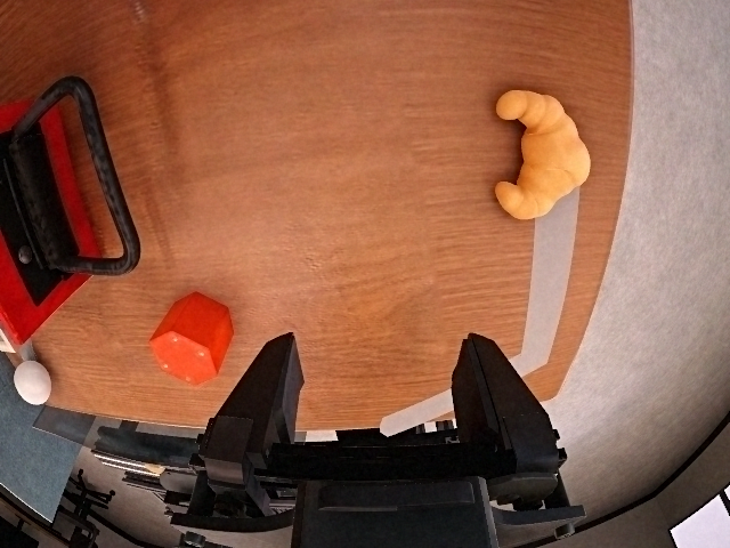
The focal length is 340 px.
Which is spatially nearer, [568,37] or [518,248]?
[568,37]

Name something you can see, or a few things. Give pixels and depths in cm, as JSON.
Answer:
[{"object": "orange toy croissant", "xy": [552, 136], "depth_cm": 13.4}, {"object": "drawer", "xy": [32, 216], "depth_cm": 10.9}, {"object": "red hexagonal block", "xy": [201, 343], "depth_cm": 16.3}, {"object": "white egg", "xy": [30, 371], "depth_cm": 20.2}]

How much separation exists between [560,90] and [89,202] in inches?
10.77

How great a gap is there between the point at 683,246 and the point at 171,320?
1.638 m

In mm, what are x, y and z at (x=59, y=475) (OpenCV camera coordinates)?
(-419, 277, 270)

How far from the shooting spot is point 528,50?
0.127m

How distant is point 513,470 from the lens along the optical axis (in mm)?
64

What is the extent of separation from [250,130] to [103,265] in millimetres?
99

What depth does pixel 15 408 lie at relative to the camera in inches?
9.14

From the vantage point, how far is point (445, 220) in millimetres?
173

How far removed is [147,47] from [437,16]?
141mm

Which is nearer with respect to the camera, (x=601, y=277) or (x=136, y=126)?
(x=136, y=126)

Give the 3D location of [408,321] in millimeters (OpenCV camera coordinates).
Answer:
(27, 29, 205)

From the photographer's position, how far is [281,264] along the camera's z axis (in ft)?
0.599

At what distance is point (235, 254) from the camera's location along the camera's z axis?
7.02 inches

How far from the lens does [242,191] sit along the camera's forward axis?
0.527ft

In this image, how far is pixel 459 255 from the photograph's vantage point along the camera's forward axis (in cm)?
18.3

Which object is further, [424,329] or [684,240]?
[684,240]
